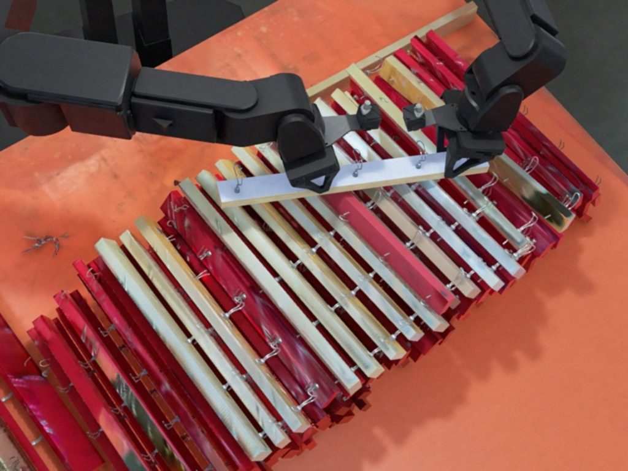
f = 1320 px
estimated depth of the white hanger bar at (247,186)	1.8 meters.
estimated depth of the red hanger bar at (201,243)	1.9 meters.
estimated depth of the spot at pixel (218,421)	1.8 meters.
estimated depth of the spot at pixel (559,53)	1.7 meters.
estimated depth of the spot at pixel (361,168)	1.8 meters.
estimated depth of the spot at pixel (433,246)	1.8 meters.
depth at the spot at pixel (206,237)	1.8 meters.
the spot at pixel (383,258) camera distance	1.8 meters.
